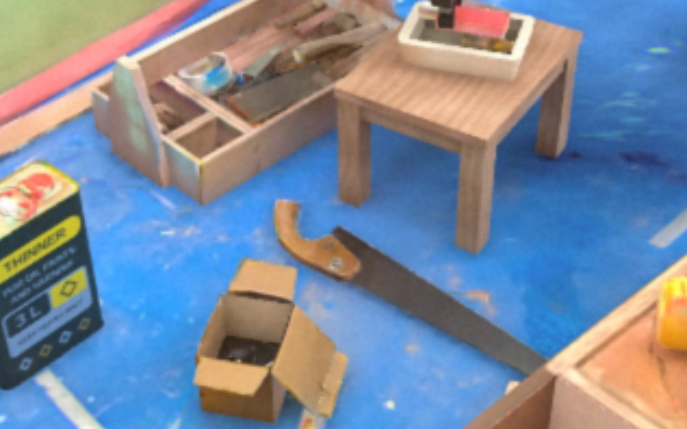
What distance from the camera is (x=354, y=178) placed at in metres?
1.88

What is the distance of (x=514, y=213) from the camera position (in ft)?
6.24

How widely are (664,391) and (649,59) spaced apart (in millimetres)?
1085

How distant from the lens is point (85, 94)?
211.2 cm

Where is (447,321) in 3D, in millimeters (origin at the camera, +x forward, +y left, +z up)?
(1727, -134, -139)

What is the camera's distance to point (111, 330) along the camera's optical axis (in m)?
1.73

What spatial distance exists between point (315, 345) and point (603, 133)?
2.163 feet

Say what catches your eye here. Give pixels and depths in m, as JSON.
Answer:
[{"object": "low wooden stool", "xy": [438, 113], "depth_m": 1.745}, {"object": "hand saw", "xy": [323, 254], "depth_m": 1.815}, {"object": "dark blue tin", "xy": [14, 287], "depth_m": 1.571}, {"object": "red box", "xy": [482, 18], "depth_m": 1.789}]

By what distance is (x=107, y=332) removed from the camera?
5.669 ft

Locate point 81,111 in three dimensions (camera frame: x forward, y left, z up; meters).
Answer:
(2.079, 0.416, 0.164)

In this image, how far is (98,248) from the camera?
6.082 feet

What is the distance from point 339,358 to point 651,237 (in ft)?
1.64

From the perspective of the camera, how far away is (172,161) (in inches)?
75.68

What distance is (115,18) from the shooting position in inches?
87.24

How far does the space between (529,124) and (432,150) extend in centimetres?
16.4
